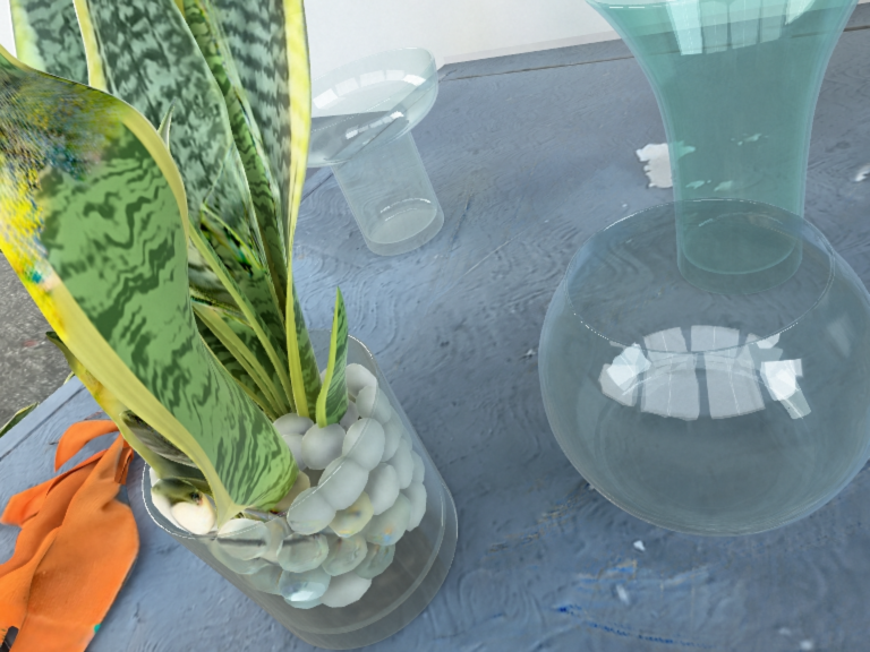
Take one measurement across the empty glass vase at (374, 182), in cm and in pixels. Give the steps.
Actual span: about 22.0 cm
Opposite edges: (369, 55), (378, 254)
Span in pixels = sqrt((378 - 369)^2 + (254 - 55)^2) = 199 px
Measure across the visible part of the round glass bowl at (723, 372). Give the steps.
Actual span: about 17.0 cm
Opposite edges: (704, 196), (704, 536)
Span in pixels = 536 - 196 = 340 px
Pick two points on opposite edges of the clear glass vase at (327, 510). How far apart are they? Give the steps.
Actual span: about 11.9 cm
Opposite edges: (224, 577), (425, 448)
Span in pixels = sqrt((425 - 224)^2 + (577 - 448)^2) = 239 px
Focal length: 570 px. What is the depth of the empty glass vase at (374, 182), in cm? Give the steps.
Distance = focal length * actual span / span in pixels = 570 * 22.0 / 199 = 63.0 cm
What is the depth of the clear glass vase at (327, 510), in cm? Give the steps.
Distance = focal length * actual span / span in pixels = 570 * 11.9 / 239 = 28.4 cm
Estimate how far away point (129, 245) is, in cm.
16.8
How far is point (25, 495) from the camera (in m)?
0.532
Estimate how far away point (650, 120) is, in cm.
67.6
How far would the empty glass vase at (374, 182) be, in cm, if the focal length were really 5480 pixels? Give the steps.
Distance = focal length * actual span / span in pixels = 5480 * 22.0 / 199 = 605.8 cm
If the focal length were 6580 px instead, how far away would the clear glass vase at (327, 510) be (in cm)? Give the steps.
Distance = focal length * actual span / span in pixels = 6580 * 11.9 / 239 = 327.6 cm
